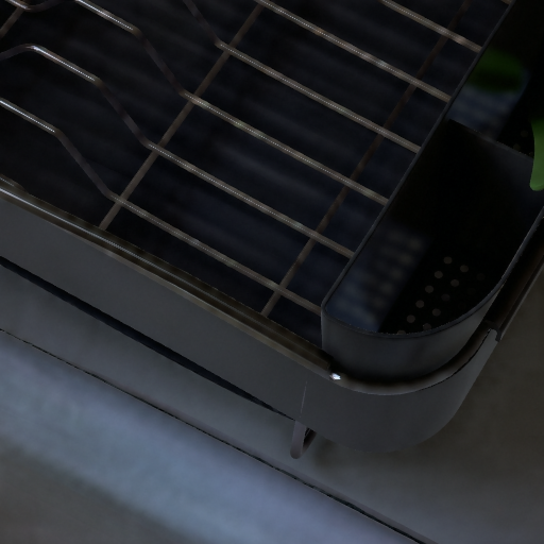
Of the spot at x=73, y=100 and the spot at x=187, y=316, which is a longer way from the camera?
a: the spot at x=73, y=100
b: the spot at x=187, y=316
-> a
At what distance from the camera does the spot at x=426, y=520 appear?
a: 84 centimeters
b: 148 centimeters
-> a
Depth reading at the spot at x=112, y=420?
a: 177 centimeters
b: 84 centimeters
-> b
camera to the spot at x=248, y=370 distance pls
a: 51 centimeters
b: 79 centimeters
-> b
